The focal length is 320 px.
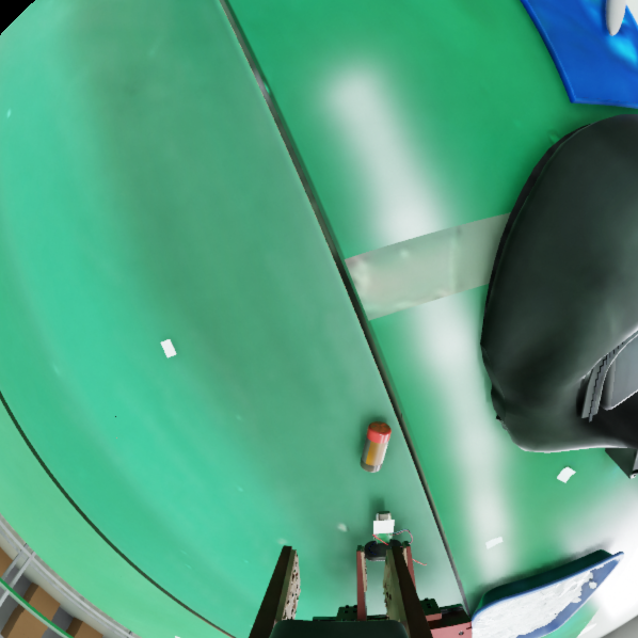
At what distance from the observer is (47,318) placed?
0.207 m

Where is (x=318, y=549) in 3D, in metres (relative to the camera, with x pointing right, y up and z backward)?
(-0.005, -0.221, -0.251)

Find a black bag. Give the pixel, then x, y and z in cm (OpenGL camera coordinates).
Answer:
[568,251], at (12.2, 3.7, -12.2)

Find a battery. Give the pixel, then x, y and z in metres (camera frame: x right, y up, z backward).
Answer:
[373,448], at (0.036, -0.085, -0.196)

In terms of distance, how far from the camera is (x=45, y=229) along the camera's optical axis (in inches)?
7.37

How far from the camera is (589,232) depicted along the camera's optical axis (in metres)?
0.113

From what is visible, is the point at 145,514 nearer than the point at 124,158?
No

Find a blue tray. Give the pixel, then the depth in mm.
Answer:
(570, 571), 228 mm

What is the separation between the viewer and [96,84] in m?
0.156

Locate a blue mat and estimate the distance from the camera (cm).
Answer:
(591,84), 12.2 cm

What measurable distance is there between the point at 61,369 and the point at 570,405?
37.9 centimetres

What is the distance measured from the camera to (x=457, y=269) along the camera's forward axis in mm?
174

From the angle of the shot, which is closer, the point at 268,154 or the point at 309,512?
the point at 268,154

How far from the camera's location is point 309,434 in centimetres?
21.4

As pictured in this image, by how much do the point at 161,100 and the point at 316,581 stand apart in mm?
460

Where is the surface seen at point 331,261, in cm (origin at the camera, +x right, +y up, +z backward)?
(0.7, 3.3, -18.3)

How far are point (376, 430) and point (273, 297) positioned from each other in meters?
0.106

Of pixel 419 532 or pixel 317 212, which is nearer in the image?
pixel 317 212

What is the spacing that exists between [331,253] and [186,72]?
0.528 feet

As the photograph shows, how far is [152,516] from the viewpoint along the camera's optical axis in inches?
10.15

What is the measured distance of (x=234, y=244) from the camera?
0.184 m
